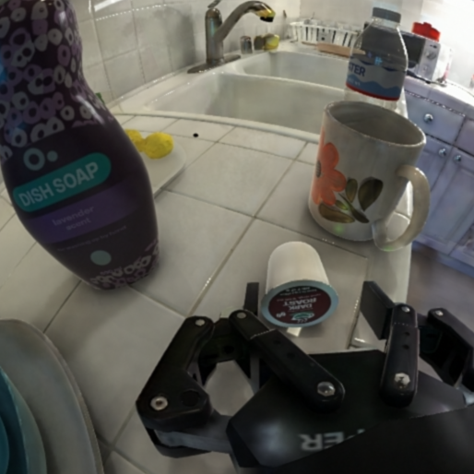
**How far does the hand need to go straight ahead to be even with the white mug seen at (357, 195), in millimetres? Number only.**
37

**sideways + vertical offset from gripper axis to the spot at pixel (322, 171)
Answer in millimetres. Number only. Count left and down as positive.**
(-17, -77)

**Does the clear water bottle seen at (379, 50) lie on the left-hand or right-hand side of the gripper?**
right

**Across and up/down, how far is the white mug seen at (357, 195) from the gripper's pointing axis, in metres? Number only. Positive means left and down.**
(-0.041, -0.061)

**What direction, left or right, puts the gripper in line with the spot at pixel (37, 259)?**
left

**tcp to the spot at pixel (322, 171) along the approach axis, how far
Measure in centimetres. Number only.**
5.6

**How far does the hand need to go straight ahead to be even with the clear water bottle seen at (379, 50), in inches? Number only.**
2.9

